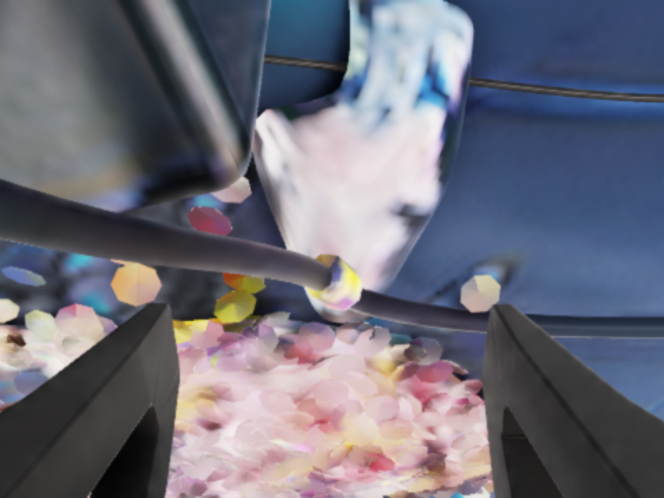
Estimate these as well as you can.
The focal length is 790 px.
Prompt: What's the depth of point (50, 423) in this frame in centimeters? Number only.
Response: 7.4

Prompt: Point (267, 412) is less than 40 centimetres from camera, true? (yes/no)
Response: yes

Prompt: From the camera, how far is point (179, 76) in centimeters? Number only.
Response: 6.5

